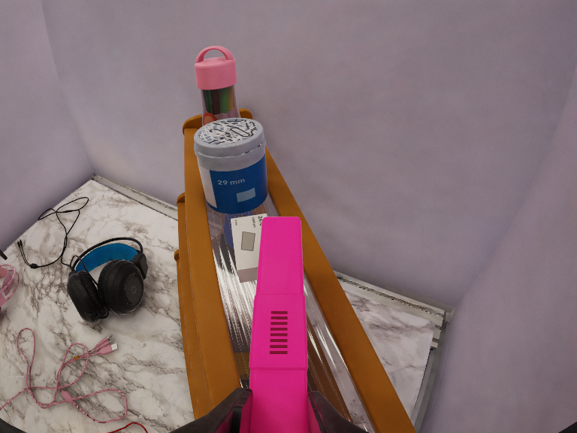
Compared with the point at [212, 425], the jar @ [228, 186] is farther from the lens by 17.7 centimeters.
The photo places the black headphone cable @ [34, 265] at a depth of 55.0 centimeters.
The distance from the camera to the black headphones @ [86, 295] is 41.3 centimeters.
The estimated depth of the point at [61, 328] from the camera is 44.5 centimeters.
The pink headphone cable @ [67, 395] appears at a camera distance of 33.7 centimeters.
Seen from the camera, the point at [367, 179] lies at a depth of 42.4 centimeters.
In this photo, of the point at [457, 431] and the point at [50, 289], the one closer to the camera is the point at [457, 431].
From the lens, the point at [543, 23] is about 17.3 centimeters away.
